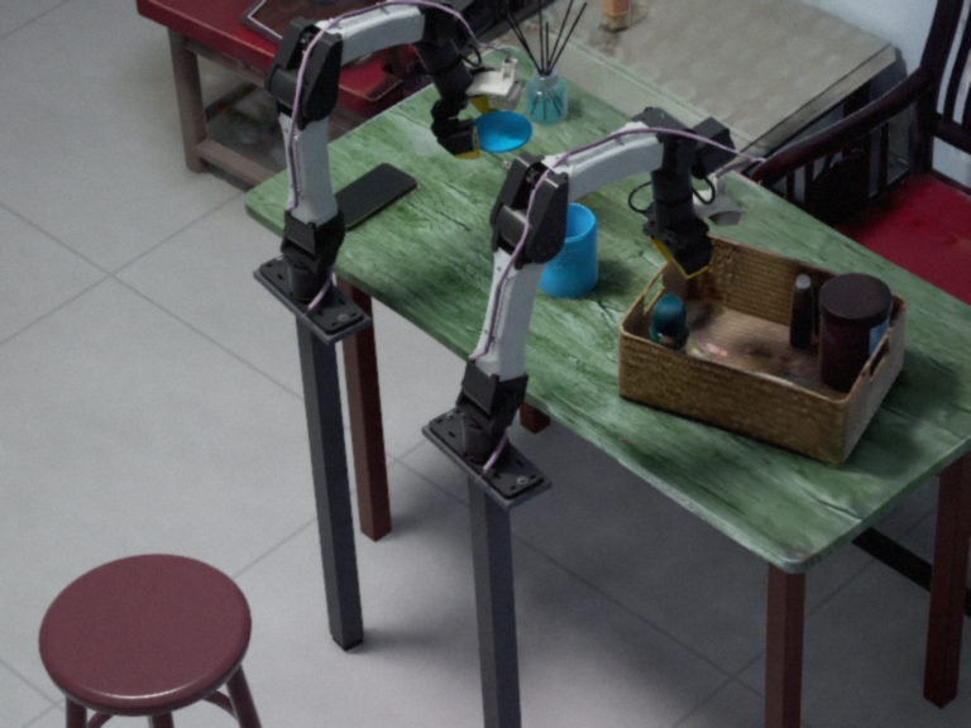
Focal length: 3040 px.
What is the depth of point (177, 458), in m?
5.521
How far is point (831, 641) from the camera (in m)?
5.107
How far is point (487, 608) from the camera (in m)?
4.545
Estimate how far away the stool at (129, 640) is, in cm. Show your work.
Physical span ≈ 32.0 cm
Endpoints: (37, 640), (250, 640)
Apparent span = 250 - 37 = 213 px
Depth = focal length * physical span / apparent span = 3040 * 32.0 / 213 = 456.7 cm
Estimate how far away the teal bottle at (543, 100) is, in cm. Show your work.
Physical span ≈ 6.6 cm
Endpoints: (525, 101), (566, 99)
Apparent span = sqrt((566 - 525)^2 + (101 - 99)^2) = 41 px
Depth = focal length * physical span / apparent span = 3040 * 6.6 / 41 = 489.4 cm
